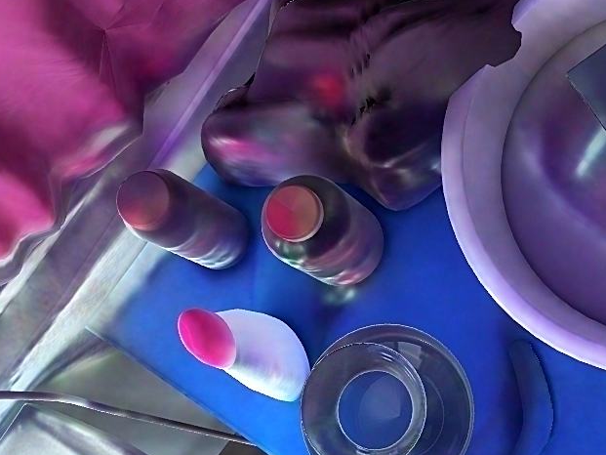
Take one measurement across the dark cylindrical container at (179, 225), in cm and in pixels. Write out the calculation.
True size: about 6.2 cm
Endpoints: (169, 250), (197, 186)
Size in pixels = sqrt((197 - 169)^2 + (250 - 186)^2) = 70 px
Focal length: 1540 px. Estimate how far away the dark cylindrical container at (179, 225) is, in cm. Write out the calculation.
Depth = focal length * true size / size in pixels = 1540 * 6.2 / 70 = 136.4 cm
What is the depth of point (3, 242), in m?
1.279
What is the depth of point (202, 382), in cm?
148.7
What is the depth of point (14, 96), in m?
1.201
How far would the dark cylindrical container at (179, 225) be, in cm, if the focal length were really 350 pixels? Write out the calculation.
Depth = focal length * true size / size in pixels = 350 * 6.2 / 70 = 31.0 cm
